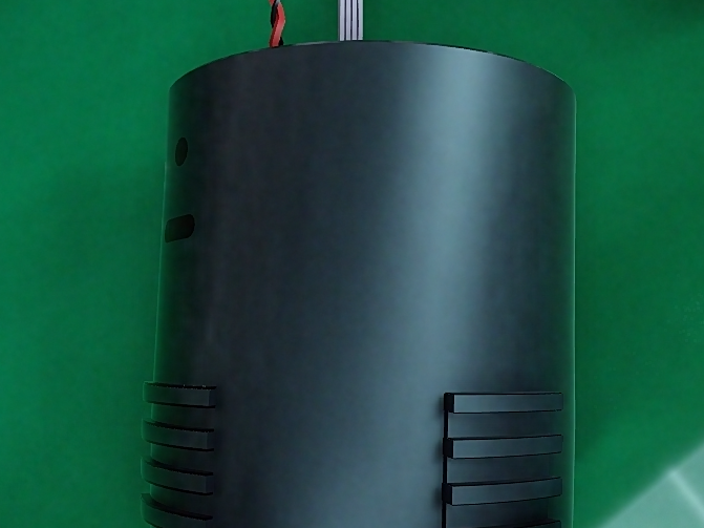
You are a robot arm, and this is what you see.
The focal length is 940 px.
### How far away from the viewer does the dark housing near (421, 275) sit (cm)?
10 cm.

### Depth of point (480, 132) from the viewer (cm)?
10 cm.

### Find the depth of point (258, 149). Give it in cm.
11 cm.

### Would you say point (319, 118) sits under 7 cm away from the camera? (yes/no)
No.

### Compute the depth of point (526, 446) in camera coordinates. Give it in cm.
10 cm.

### How far back from the lens is point (553, 243) (cm)?
11 cm.

